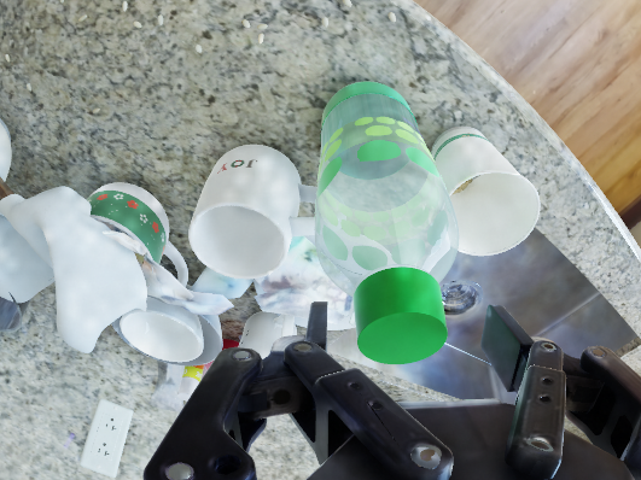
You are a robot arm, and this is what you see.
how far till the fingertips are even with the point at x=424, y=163 about 6.4 centimeters
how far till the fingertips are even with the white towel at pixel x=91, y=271 about 13.1 centimeters
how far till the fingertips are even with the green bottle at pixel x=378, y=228 about 2.3 centimeters
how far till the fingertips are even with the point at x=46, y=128 about 21.4 centimeters
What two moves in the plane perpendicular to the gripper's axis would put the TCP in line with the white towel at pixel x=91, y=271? left by 25.6 centimeters, down by 2.7 centimeters
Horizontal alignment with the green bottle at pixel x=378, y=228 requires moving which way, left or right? left
